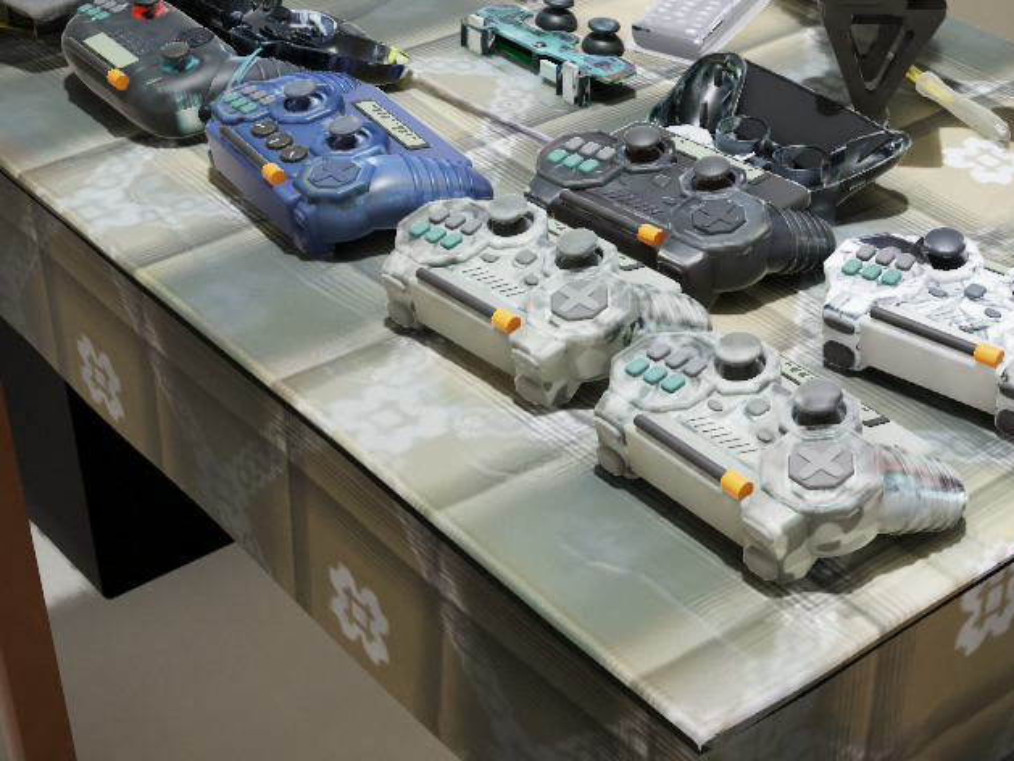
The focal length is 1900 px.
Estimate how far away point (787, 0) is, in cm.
125.5
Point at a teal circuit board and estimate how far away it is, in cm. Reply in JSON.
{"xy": [503, 28], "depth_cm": 116.7}
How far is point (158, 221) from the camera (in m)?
1.00
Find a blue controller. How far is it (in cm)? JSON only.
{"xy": [329, 137], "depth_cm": 98.9}
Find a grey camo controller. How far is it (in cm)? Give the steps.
Position in the image: (577, 294)
Edges: (500, 369), (584, 228)
Apparent size = sqrt((584 - 500)^2 + (369 - 228)^2) = 164 px
Physical size: about 7.5 cm
Depth = focal length * physical size / apparent size = 1900 * 7.5 / 164 = 86.9 cm
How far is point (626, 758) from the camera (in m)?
0.75
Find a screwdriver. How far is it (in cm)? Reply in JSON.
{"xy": [932, 87], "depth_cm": 112.4}
